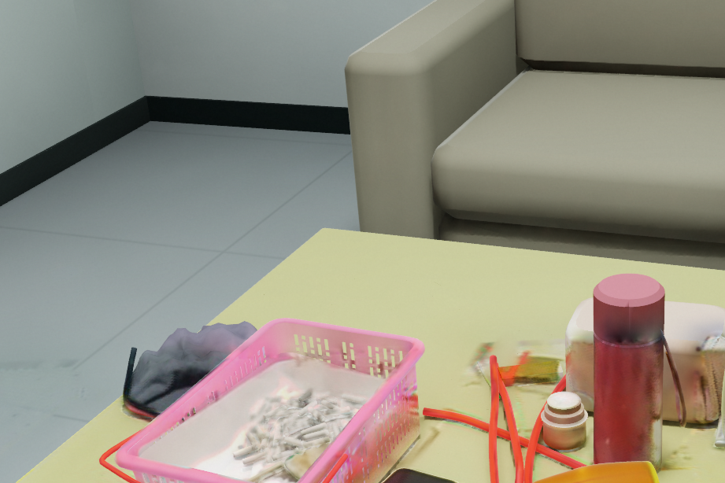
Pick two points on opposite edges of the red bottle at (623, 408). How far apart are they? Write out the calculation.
Real size: about 7.1 cm
Endpoints: (593, 408), (662, 409)
Size in the image = sqrt((662 - 593)^2 + (409 - 408)^2) = 69 px
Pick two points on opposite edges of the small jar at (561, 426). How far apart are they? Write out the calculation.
Real size: about 4.6 cm
Endpoints: (543, 427), (585, 426)
Size in the image = sqrt((585 - 543)^2 + (427 - 426)^2) = 42 px
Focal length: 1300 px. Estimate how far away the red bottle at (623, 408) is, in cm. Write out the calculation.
Depth = focal length * real size / size in the image = 1300 * 7.1 / 69 = 133.8 cm
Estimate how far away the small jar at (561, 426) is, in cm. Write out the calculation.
Depth = focal length * real size / size in the image = 1300 * 4.6 / 42 = 142.4 cm
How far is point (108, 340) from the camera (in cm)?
286.3
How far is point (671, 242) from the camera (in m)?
2.429
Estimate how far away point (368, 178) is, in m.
2.625
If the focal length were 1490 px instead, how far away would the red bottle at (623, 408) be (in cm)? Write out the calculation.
Depth = focal length * real size / size in the image = 1490 * 7.1 / 69 = 153.3 cm
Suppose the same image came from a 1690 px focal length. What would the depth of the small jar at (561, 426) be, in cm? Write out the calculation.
Depth = focal length * real size / size in the image = 1690 * 4.6 / 42 = 185.1 cm
